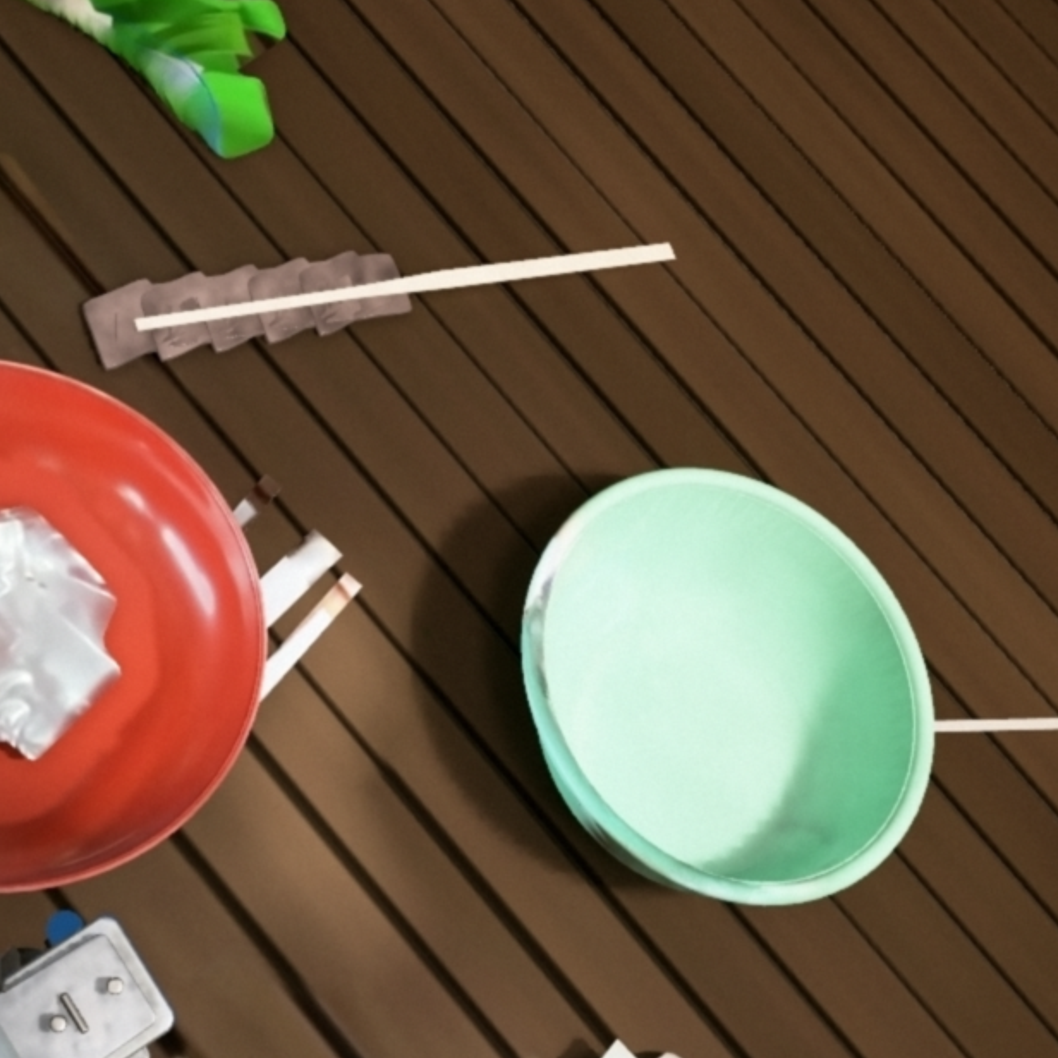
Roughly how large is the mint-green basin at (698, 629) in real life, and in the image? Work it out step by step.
True span ≈ 26.9 cm
Opposite edges: (665, 469), (789, 903)
Apparent span = √((789 − 665)² + (903 − 469)²) = 451 px
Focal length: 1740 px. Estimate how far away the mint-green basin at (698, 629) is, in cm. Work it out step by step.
Depth = focal length × true span ÷ apparent span = 1740 × 26.9 ÷ 451 = 103.8 cm
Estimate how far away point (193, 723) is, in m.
0.95
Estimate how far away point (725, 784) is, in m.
1.10
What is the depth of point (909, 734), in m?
1.06
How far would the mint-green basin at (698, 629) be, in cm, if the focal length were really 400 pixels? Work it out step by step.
Depth = focal length × true span ÷ apparent span = 400 × 26.9 ÷ 451 = 23.9 cm
